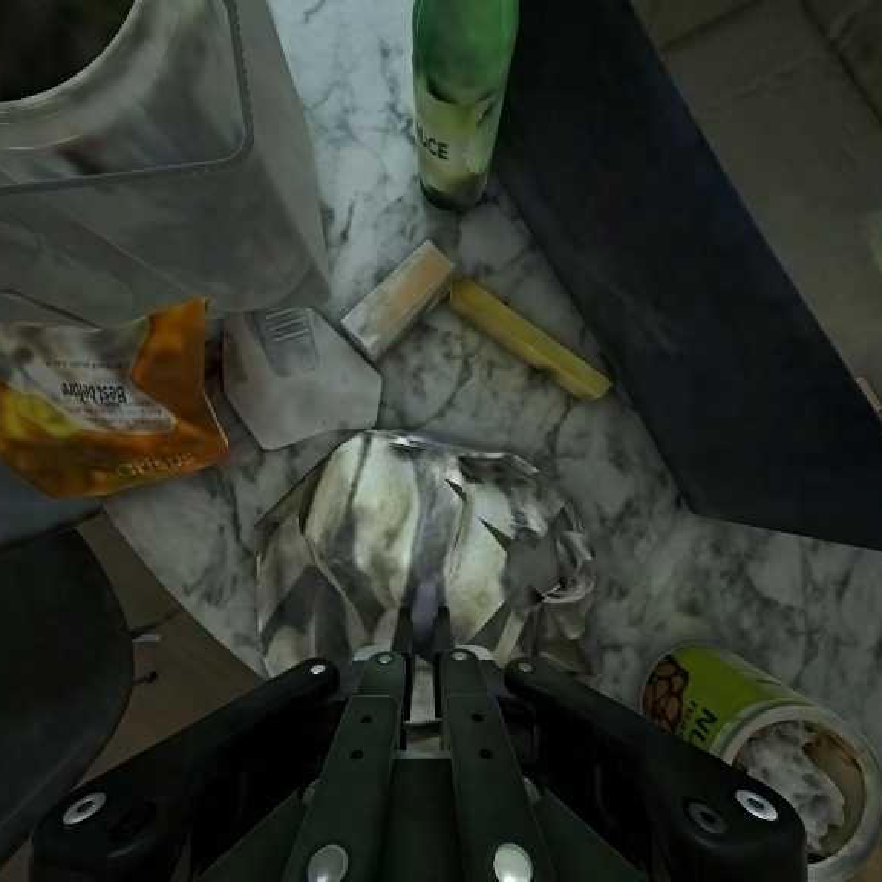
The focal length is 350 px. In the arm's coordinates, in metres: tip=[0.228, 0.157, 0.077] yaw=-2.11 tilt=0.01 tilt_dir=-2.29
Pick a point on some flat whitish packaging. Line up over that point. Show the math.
Flat whitish packaging: pixel (296, 349)
Going straight down, the gripper lands at: (423, 567)
Gap right in the image ~ -0.083 m
Gap up in the image ~ 0.145 m
Image right, in the arm's axes = (cos(yaw), sin(yaw)) = (cos(-2.11), sin(-2.11)) = (-0.513, -0.858)
Image up, in the arm's axes = (-sin(yaw), cos(yaw)) = (0.858, -0.513)
Move = gap right * image right + gap up * image up = -0.083 * (-0.513, -0.858) + 0.145 * (0.858, -0.513) = (0.167, -0.003) m
Goal = tip + move = (0.228, 0.157) + (0.167, -0.003) = (0.395, 0.154) m
Distance to move = sqrt(0.167**2 + (-0.003)**2) = 0.167 m
Lined up already (within 0.02 m)? 0.167 >= 0.02, so no
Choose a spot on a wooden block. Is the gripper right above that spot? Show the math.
Wooden block: pixel (395, 319)
Going straight down, the gripper lands at: (423, 567)
Gap right in the image ~ -0.017 m
Gap up in the image ~ 0.159 m
Image right, in the arm's axes = (cos(yaw), sin(yaw)) = (cos(-2.11), sin(-2.11)) = (-0.513, -0.858)
Image up, in the arm's axes = (-sin(yaw), cos(yaw)) = (0.858, -0.513)
Move = gap right * image right + gap up * image up = -0.017 * (-0.513, -0.858) + 0.159 * (0.858, -0.513) = (0.145, -0.067) m
Goal = tip + move = (0.228, 0.157) + (0.145, -0.067) = (0.373, 0.090) m
Distance to move = sqrt(0.145**2 + (-0.067)**2) = 0.160 m
Lined up (within 0.02 m)? 0.160 >= 0.02, so no
